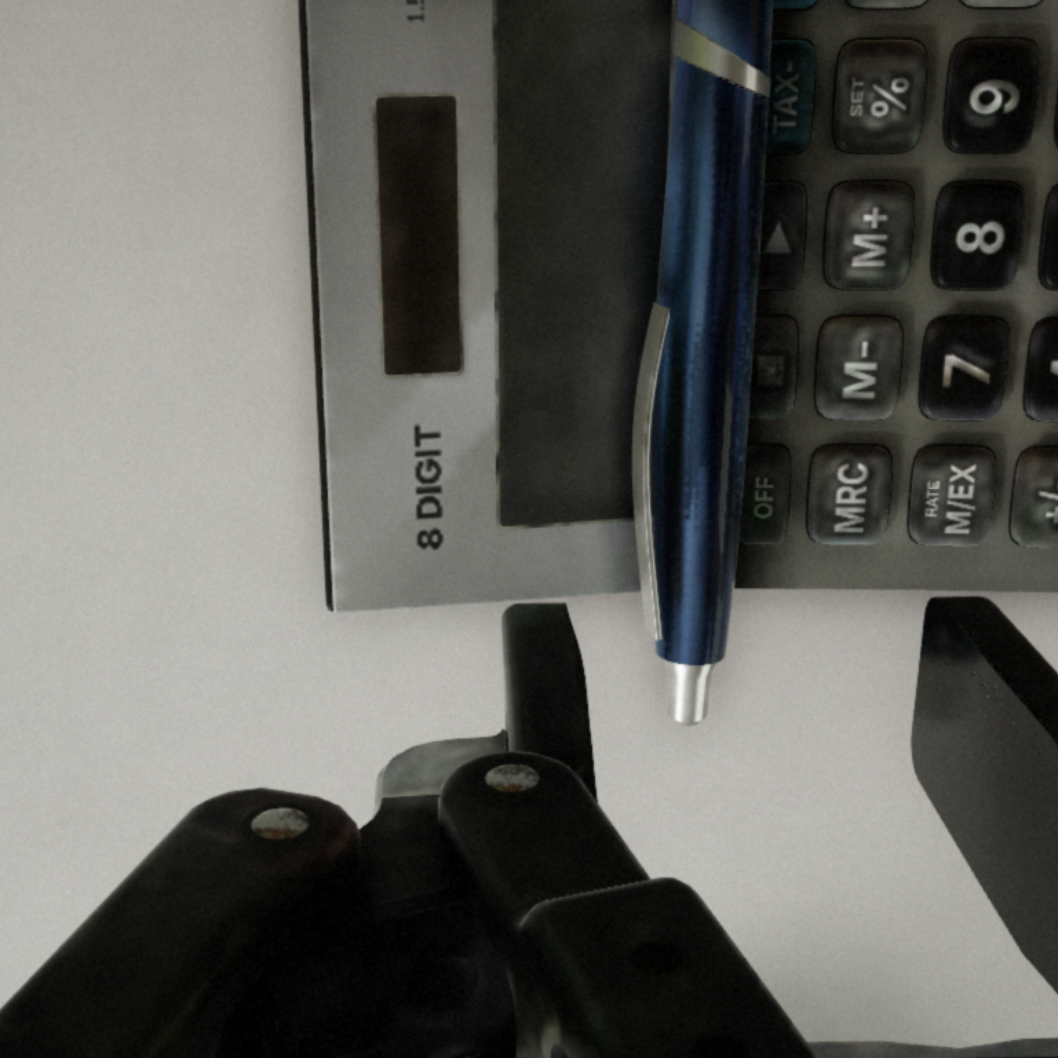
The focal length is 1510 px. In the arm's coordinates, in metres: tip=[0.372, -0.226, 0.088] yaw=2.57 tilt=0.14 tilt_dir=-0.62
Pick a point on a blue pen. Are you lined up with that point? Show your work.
Blue pen: at (689, 498)
Where the gripper would land: (727, 555)
Error right in the image ≈ -0.006 m
Error up in the image ≈ 0.009 m
Image right, in the arm's axes = (cos(yaw), sin(yaw)) = (cos(2.57), sin(2.57)) = (-0.841, 0.541)
Image up, in the arm's axes = (-sin(yaw), cos(yaw)) = (-0.541, -0.841)
Move = error right × image right + error up × image up = -0.006 × (-0.841, 0.541) + 0.009 × (-0.541, -0.841) = (0.000, -0.011) m
Goal = tip + move = (0.372, -0.226) + (0.000, -0.011) = (0.372, -0.237) m
Distance to move = √(0.000² + (-0.011)²) = 0.011 m
Lined up (within 0.02 m)? 0.011 < 0.02, so yes
